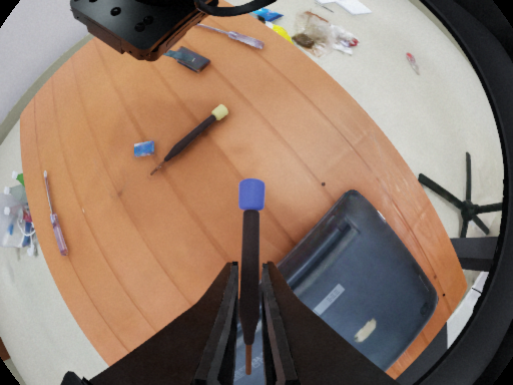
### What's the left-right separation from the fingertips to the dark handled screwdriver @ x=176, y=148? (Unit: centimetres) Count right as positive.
-7.5

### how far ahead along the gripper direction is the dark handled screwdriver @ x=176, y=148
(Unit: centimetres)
12.5

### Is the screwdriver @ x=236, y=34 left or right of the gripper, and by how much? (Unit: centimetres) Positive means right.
-2.2

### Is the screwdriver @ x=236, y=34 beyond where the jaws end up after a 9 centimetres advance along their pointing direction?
Yep

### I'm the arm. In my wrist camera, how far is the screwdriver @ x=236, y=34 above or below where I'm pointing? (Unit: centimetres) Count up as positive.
16.8

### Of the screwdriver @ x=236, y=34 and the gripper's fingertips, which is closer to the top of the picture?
The screwdriver @ x=236, y=34

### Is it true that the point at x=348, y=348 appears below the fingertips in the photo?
Yep

